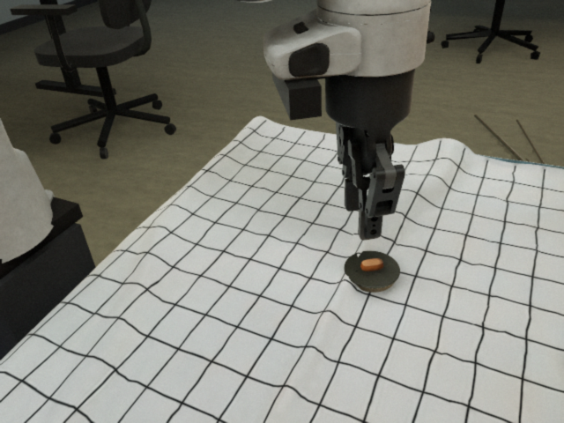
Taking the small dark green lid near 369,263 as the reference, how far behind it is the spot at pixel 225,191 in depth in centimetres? 16.8 cm
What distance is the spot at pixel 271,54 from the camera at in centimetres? 37.8 cm
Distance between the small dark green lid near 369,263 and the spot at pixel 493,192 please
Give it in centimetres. 24.9 cm
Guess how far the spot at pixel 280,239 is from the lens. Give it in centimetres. 61.0 cm
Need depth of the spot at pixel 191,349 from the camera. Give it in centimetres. 47.6 cm
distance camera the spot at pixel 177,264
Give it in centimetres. 58.0 cm
